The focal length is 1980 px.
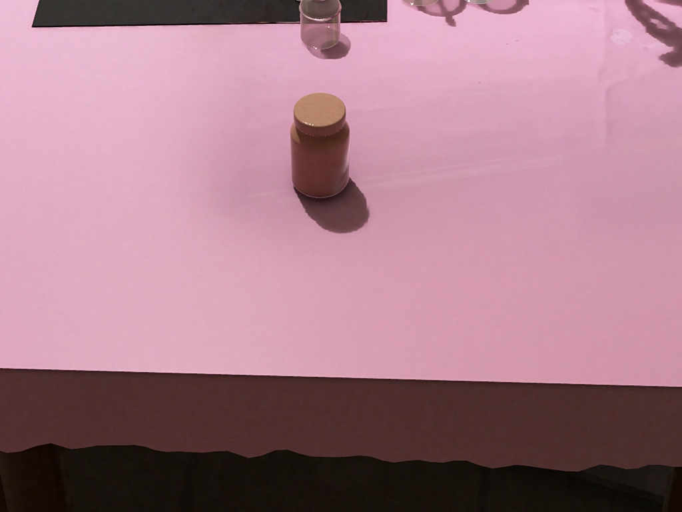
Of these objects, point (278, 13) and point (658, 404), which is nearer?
point (658, 404)

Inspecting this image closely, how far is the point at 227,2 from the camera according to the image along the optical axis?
225.1 cm

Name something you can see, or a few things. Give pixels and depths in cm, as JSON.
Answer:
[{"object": "clear jar", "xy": [314, 21], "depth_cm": 216.4}, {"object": "brown jar", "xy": [309, 168], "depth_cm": 199.4}]

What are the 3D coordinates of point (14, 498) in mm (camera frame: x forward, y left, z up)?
(2206, 363, -270)

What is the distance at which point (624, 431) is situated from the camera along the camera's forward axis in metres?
1.902

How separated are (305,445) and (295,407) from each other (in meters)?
0.062

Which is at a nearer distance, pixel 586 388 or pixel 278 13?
pixel 586 388

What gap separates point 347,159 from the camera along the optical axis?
2.008 metres

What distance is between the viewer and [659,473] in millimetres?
2642

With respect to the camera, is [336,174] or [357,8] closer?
[336,174]

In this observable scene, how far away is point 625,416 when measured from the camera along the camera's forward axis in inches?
74.25

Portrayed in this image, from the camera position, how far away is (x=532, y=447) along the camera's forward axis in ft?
6.315

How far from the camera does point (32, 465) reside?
2.160 metres

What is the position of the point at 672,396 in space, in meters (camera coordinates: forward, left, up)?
(1.855, -0.311, -0.131)

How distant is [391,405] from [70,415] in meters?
0.314

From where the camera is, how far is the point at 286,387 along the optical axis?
73.68 inches

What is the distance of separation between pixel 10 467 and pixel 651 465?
0.917m

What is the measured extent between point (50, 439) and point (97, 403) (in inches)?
3.39
